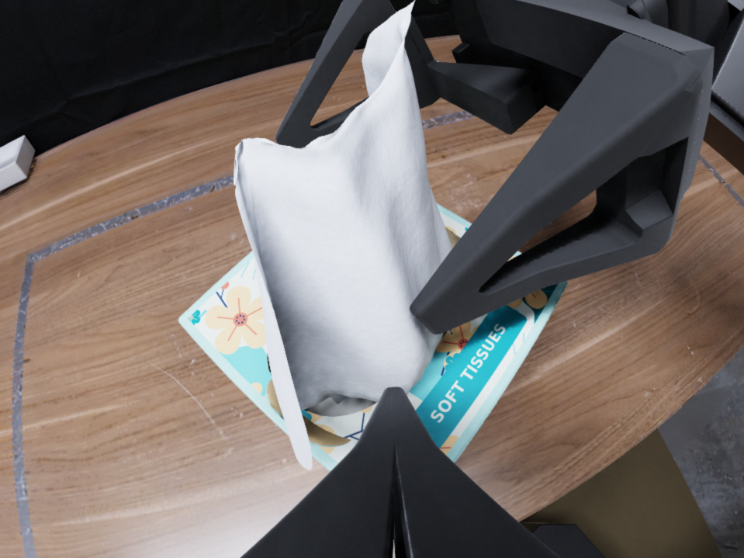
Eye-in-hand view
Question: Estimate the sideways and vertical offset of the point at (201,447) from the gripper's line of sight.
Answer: Left: 168 mm and down: 193 mm

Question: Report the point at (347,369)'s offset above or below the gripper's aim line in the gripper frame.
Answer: Up: 8 mm

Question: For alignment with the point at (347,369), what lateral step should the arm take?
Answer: Left: 13 mm

